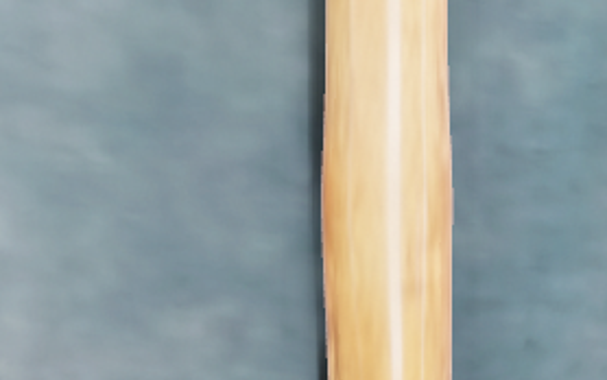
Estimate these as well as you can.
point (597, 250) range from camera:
24.8 centimetres
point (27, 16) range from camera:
24.4 centimetres
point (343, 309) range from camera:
22.5 centimetres
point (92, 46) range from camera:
24.4 centimetres
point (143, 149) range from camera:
25.0 centimetres
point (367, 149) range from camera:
21.1 centimetres
